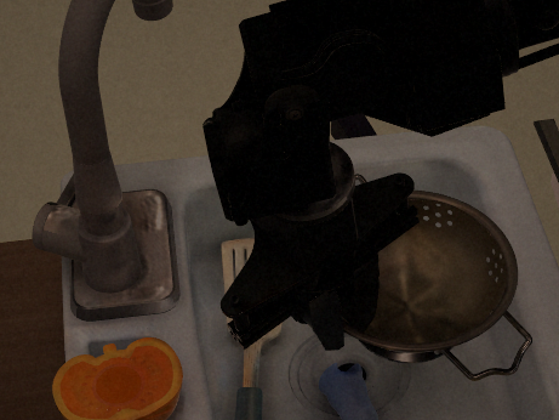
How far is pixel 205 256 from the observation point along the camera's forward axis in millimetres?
790

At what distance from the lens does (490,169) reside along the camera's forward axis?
0.76 m

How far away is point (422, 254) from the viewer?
65.4cm

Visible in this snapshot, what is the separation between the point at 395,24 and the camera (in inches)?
17.72

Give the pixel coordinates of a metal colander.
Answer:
(458, 307)

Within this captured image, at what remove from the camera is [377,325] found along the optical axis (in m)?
0.63

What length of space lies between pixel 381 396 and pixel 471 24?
32.4 centimetres

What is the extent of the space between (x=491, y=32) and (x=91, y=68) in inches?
8.36

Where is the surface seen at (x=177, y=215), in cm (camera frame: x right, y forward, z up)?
(-5.8, 73.7, -0.3)

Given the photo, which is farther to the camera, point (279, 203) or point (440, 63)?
point (279, 203)

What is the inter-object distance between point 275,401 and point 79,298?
12.4 centimetres

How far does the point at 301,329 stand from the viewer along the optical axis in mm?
752

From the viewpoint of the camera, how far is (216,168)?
19.18 inches

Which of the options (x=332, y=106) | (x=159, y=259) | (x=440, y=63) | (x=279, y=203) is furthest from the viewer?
(x=159, y=259)

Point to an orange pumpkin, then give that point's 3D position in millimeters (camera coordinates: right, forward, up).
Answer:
(102, 385), at (-85, 623, -84)

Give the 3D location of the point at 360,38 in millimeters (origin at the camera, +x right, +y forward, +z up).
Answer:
(27, 437, 58)

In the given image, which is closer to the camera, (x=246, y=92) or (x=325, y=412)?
(x=246, y=92)

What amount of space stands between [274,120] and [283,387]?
0.981ft

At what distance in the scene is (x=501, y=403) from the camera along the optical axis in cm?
71.1
